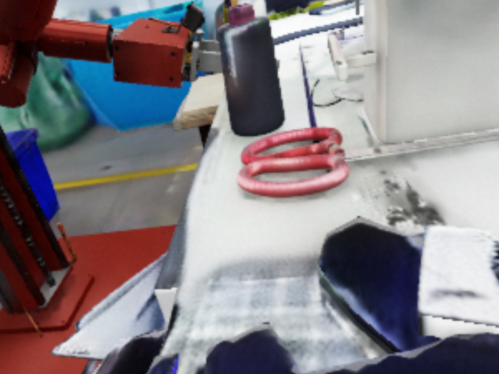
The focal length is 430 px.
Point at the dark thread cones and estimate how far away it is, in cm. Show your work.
Pixel: (250, 54)
Edge pixels: (239, 5), (260, 135)
Apparent span = √((260 - 239)² + (135 - 5)²) = 132 px
Real span ≈ 10.9 cm
Distance from the camera = focal length · real span / apparent span = 430 · 10.9 / 132 = 35.5 cm
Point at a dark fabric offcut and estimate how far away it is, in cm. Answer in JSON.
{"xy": [368, 261], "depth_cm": 20.5}
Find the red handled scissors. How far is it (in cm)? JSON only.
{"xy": [313, 155], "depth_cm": 31.9}
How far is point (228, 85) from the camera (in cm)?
39.0
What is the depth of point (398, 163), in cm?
30.4
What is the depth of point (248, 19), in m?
0.363
